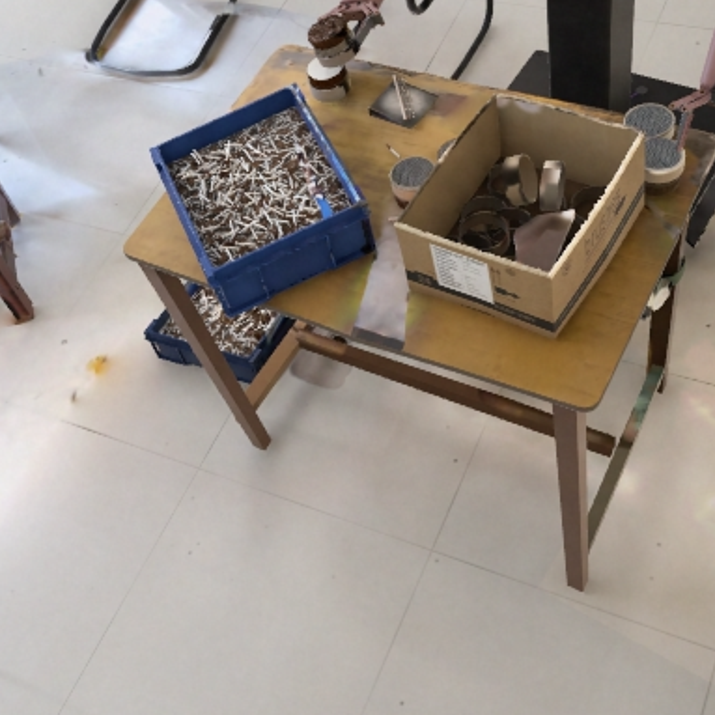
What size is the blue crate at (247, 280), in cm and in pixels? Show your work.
Physical size ≈ 29.9 cm
Edge pixels: (186, 235), (343, 163)
Size in pixels = √((343 − 186)² + (235 − 163)²) = 173 px
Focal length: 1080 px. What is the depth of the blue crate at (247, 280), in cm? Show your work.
Distance = focal length × physical size / size in pixels = 1080 × 29.9 / 173 = 186.7 cm
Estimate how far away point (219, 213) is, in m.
1.903
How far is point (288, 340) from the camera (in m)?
2.646
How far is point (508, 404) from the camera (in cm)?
241.2
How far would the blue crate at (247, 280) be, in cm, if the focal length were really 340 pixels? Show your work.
Distance = focal length × physical size / size in pixels = 340 × 29.9 / 173 = 58.8 cm
